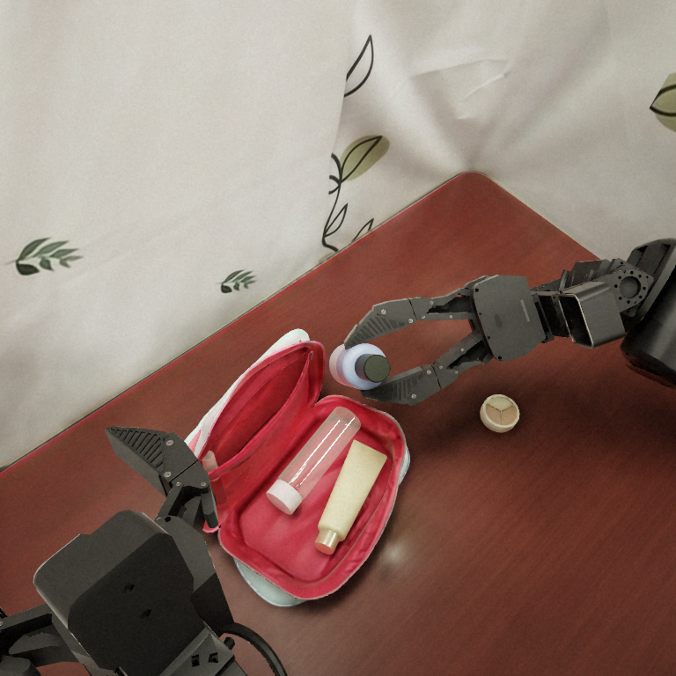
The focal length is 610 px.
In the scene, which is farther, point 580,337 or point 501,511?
point 501,511

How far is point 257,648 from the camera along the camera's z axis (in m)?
0.36

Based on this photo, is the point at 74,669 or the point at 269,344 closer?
the point at 74,669

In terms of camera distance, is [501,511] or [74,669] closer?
[74,669]

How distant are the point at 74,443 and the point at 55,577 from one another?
49.1 cm

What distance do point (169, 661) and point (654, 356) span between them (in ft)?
1.68

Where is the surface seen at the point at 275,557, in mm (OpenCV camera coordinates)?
(-65, 228, 630)

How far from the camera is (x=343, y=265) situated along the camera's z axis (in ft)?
2.81

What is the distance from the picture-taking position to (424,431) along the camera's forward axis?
72.5 cm

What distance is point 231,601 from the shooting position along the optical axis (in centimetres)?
60.7

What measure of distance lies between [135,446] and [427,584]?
0.37 m

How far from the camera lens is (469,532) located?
663mm

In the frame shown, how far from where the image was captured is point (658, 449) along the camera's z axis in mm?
736

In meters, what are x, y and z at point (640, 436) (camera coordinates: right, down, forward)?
(0.372, 0.121, 0.744)

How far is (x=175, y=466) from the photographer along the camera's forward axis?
1.298ft

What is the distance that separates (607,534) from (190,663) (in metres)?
0.55

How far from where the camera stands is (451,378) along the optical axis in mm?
593
